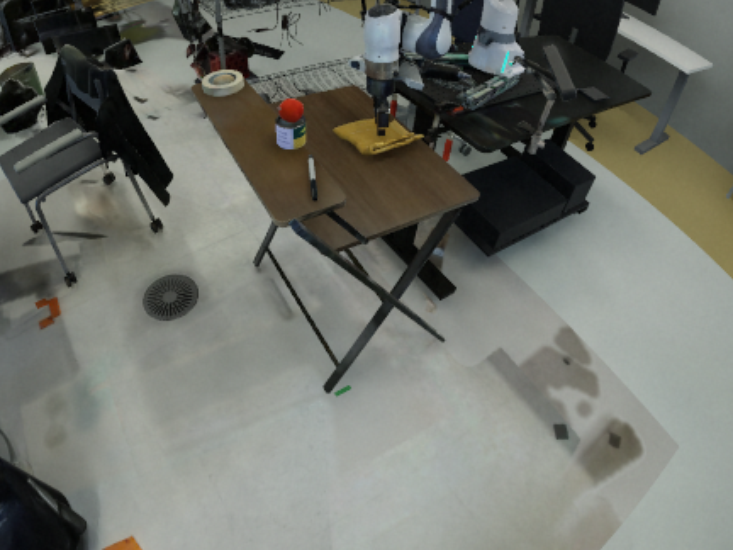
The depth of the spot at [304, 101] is 1.3 m.
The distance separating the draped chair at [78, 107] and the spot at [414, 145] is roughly 1.6 m.
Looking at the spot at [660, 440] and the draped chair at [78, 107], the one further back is the draped chair at [78, 107].
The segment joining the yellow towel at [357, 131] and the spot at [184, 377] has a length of 1.0 m.
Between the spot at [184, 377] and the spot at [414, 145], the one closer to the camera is the spot at [414, 145].
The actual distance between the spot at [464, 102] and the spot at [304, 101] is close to 0.5 m.
